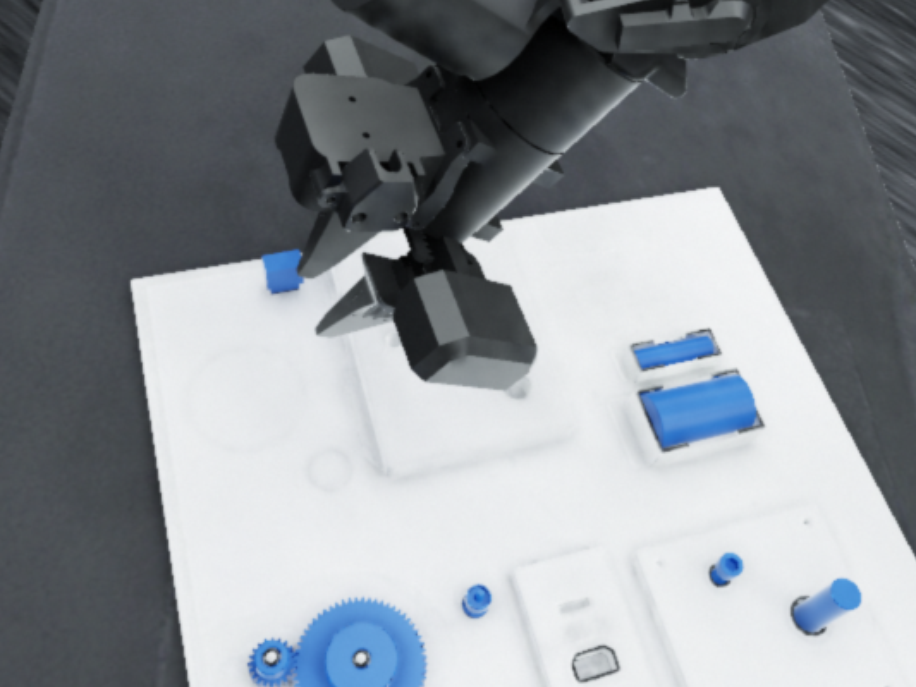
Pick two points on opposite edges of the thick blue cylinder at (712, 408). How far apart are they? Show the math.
Real span: about 6.0 cm
Edge pixels: (651, 422), (754, 399)
Span in the image = sqrt((754 - 651)^2 + (422 - 399)^2) = 106 px
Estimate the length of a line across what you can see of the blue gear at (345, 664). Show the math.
Real span: about 6.2 cm
Edge pixels: (294, 651), (424, 684)
Span in the image = sqrt((424 - 294)^2 + (684 - 651)^2) = 134 px
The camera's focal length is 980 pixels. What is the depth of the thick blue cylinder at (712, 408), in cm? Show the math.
Distance from the camera = focal length * real span / span in the image = 980 * 6.0 / 106 = 55.5 cm
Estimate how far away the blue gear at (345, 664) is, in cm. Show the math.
Distance from the camera = focal length * real span / span in the image = 980 * 6.2 / 134 = 45.3 cm
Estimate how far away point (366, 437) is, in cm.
52.8
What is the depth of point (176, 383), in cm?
52.7
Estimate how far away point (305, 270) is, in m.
0.500
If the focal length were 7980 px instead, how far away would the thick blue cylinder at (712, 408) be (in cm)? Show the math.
Distance from the camera = focal length * real span / span in the image = 7980 * 6.0 / 106 = 451.7 cm
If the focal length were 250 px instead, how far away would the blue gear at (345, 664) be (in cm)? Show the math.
Distance from the camera = focal length * real span / span in the image = 250 * 6.2 / 134 = 11.6 cm
